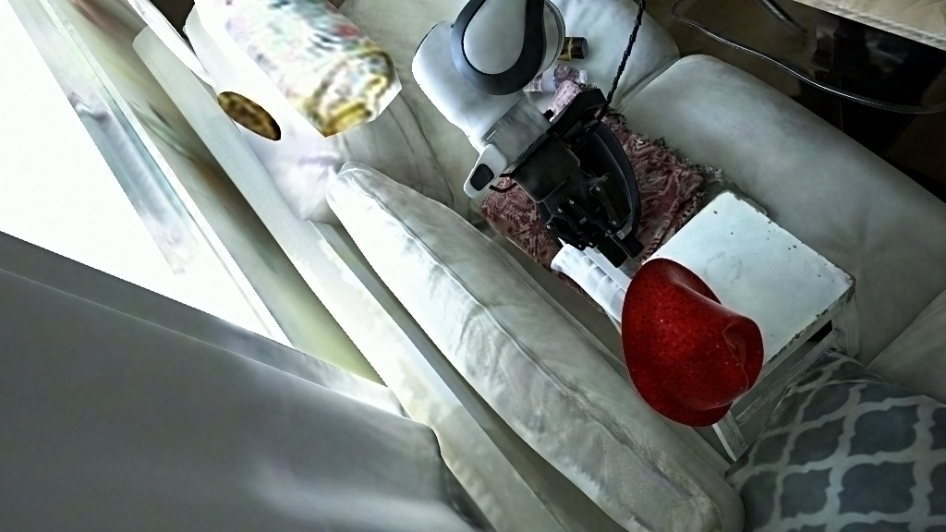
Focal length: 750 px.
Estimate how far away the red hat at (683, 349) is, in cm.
96.9
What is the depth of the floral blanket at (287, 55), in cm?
161.7
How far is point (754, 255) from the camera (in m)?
1.194
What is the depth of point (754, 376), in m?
0.980
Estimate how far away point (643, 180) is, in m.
1.523
